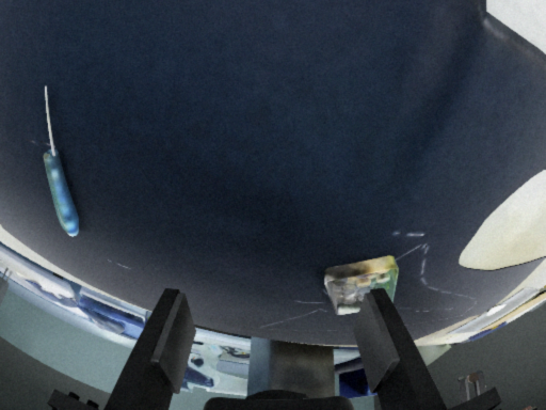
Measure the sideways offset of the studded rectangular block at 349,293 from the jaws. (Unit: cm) right: 7.0 cm
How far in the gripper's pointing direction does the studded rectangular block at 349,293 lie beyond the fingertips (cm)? 9.0 cm
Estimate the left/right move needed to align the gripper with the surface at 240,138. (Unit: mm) left: 17 mm
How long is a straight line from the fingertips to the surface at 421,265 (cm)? 16.3 cm
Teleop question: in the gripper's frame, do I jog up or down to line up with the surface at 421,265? down
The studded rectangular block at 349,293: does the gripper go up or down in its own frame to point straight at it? down
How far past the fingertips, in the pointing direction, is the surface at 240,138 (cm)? 4.6 cm
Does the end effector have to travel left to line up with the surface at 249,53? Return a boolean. true
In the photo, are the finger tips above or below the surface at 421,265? below
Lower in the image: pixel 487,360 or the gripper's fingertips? pixel 487,360
